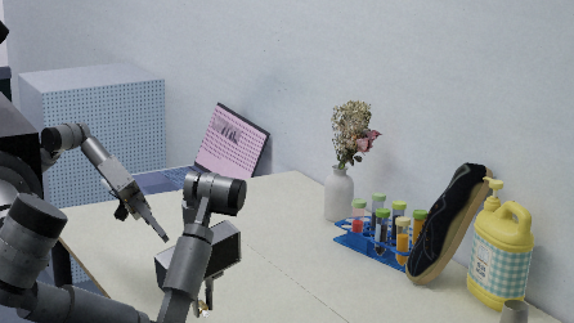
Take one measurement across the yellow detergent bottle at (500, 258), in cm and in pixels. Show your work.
Real size ≈ 22.9 cm
Edges: (494, 310), (508, 200)
Size in the image = √((508 - 494)² + (310 - 200)²) = 111 px
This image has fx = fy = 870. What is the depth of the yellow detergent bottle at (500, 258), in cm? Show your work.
Distance from the camera = focal length × real size / size in the image = 870 × 22.9 / 111 = 179.5 cm
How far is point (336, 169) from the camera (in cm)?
222.4
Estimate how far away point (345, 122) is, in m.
2.13
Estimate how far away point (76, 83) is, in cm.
342.7
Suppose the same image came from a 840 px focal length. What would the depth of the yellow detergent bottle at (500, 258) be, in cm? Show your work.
Distance from the camera = focal length × real size / size in the image = 840 × 22.9 / 111 = 173.3 cm
